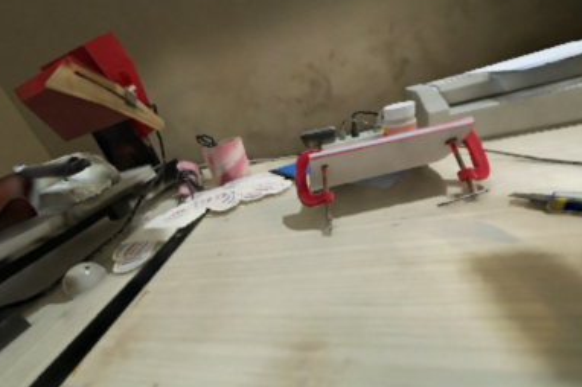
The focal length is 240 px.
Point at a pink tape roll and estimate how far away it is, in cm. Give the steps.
Location: (235, 150)
Edges: (205, 160), (243, 145)
Apparent size = sqrt((243 - 205)^2 + (160 - 145)^2) = 41 px
Physical size: about 11.3 cm
Depth = focal length * physical size / apparent size = 240 * 11.3 / 41 = 66.1 cm
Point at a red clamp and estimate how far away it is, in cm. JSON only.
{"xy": [300, 180], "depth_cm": 36.3}
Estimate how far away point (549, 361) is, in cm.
15.1
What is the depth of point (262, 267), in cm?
31.2
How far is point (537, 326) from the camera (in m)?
0.170
